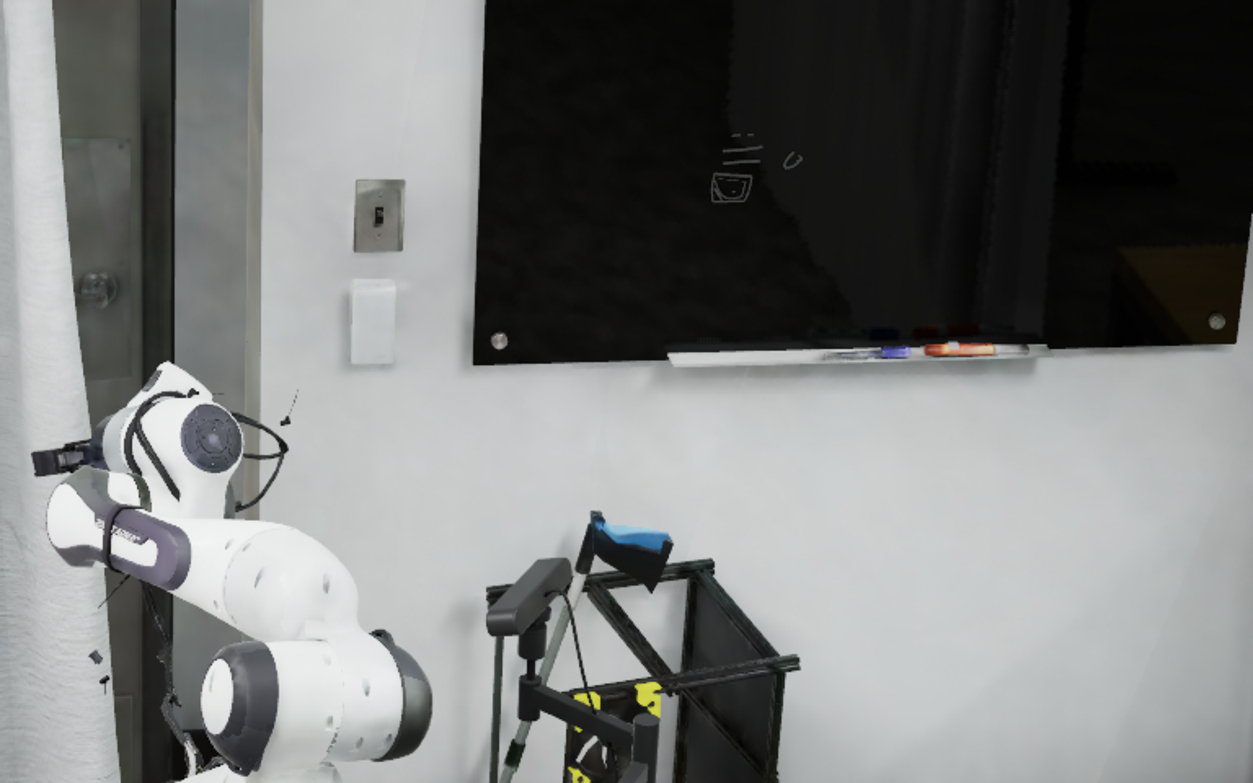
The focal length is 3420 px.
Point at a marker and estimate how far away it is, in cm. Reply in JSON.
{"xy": [1007, 348], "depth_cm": 511.4}
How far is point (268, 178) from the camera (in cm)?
487.3
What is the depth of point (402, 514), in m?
5.113
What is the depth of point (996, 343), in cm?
515.9
